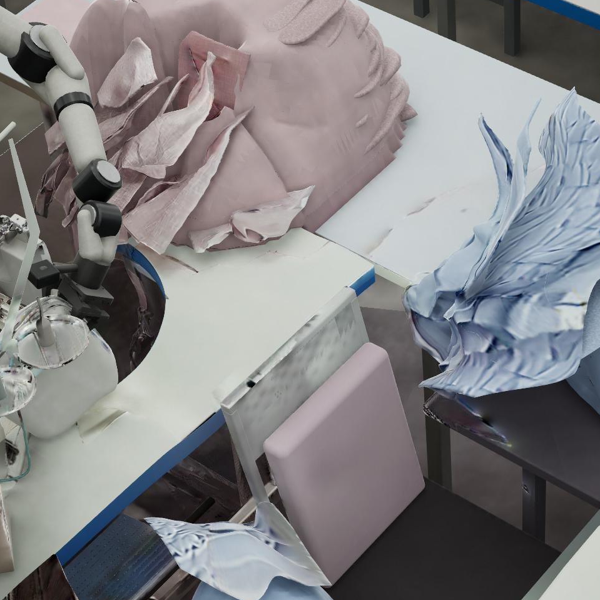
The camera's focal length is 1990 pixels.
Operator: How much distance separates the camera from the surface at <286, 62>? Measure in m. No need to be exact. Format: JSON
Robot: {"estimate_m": 3.6}
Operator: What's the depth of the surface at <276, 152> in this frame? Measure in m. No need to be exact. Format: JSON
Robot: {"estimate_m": 3.6}
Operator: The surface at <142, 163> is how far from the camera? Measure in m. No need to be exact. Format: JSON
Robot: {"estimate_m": 3.6}
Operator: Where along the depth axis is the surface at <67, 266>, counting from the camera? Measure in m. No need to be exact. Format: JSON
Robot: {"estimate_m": 3.2}
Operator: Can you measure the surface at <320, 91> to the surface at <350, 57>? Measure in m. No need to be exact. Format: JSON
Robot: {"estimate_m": 0.1}
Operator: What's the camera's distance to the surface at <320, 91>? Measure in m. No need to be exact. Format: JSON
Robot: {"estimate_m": 3.6}
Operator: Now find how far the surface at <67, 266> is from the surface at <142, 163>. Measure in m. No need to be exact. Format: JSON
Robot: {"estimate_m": 0.5}
